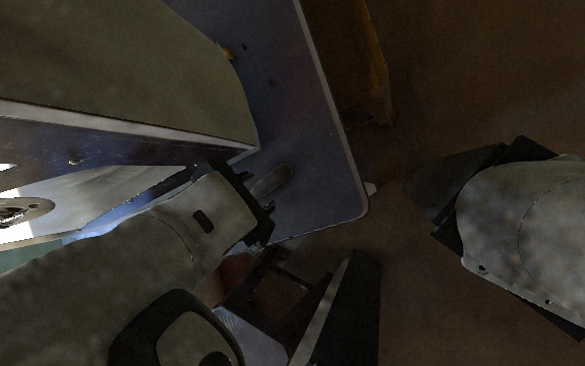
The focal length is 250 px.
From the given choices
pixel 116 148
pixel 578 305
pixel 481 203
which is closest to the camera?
pixel 578 305

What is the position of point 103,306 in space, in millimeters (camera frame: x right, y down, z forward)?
(-109, 72, 148)

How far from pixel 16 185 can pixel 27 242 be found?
0.294 meters

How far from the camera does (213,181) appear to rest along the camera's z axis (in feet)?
0.710

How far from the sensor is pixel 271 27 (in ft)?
1.426

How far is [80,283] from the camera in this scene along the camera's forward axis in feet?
0.481

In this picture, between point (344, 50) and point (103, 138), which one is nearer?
point (103, 138)

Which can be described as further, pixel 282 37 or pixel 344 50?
pixel 344 50

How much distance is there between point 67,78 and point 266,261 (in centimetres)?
101.1

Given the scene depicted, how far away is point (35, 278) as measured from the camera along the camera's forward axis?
140mm

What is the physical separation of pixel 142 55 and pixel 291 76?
9.94 inches

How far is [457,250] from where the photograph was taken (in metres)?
0.340

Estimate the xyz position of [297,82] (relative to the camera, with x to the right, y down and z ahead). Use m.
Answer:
(0.010, -0.169, 0.422)

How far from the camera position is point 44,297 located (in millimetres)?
134

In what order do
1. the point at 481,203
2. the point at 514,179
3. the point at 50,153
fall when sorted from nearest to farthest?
1. the point at 50,153
2. the point at 514,179
3. the point at 481,203

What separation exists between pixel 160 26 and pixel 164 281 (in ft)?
0.795

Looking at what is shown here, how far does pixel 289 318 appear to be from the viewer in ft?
2.724

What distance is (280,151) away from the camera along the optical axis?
439 millimetres

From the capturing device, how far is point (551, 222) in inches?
6.79

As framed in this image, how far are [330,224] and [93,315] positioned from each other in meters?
0.322

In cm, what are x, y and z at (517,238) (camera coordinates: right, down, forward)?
(19.3, 4.7, 20.9)

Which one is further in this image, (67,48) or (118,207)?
(118,207)

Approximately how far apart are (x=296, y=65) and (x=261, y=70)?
0.065 metres
